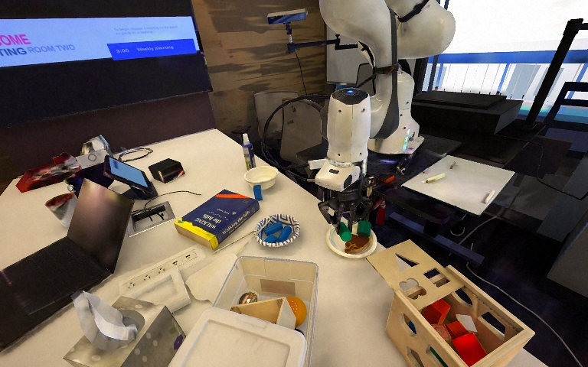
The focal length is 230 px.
(1) How far is the laptop near column 107, row 222 from me, looking through this camera in cm? A rough figure will do. Return JSON.
Solution: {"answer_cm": 72}
(2) How much farther away does the spot at pixel column 402, row 134 sit than the wooden shape sorter box near column 426, row 290 in cm? A rough figure will do. Return JSON.
Solution: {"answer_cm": 31}
(3) Where along the depth axis is the blue book near column 230, row 215, counting from the camera in cm? A rough figure will do. Return JSON.
Solution: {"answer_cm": 80}
(4) the depth at the black tablet near column 115, row 167 in cm? A rough figure will do. Return JSON.
Solution: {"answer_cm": 96}
(5) Estimate the camera's range to the spot at pixel column 112, row 106. Measure in cm. A rough figure will do. Return JSON.
Solution: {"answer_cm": 141}
(6) Is it the white flat panel near column 467, row 197 or the spot at pixel column 390, row 278 that's closer to the camera? Return JSON.
Solution: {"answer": "spot at pixel column 390, row 278"}
(7) Is the control box near column 475, row 120 at a shallower depth than the black box near column 174, row 167? Return JSON.
Solution: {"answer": true}
(8) What's the camera's distance to the spot at pixel column 452, row 125 in cm? A rough figure will do. Return JSON.
Solution: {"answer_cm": 107}
